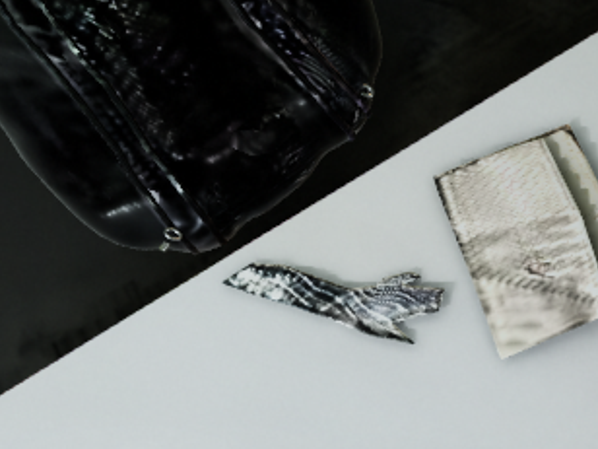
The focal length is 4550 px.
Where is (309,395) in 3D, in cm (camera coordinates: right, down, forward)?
(0.9, 14.3, 380.3)

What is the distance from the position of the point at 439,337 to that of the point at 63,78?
388mm

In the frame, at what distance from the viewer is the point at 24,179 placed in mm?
4119

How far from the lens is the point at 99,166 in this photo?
3.90 meters

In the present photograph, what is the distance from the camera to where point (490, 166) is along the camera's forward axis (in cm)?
380.9

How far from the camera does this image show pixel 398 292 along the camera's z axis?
3801mm

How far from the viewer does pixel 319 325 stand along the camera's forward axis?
12.519ft

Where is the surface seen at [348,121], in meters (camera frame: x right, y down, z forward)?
(0.043, -0.089, 3.942)

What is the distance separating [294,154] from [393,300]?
200 millimetres

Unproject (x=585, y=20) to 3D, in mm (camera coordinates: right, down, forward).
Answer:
(256, -182, 4057)

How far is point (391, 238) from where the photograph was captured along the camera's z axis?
382.2cm

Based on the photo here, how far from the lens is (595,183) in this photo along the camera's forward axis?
3787 millimetres

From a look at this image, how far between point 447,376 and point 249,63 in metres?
0.33

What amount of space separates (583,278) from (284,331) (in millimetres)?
258

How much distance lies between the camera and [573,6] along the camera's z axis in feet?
13.32

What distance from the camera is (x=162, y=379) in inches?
150.80

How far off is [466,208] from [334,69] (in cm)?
19.2
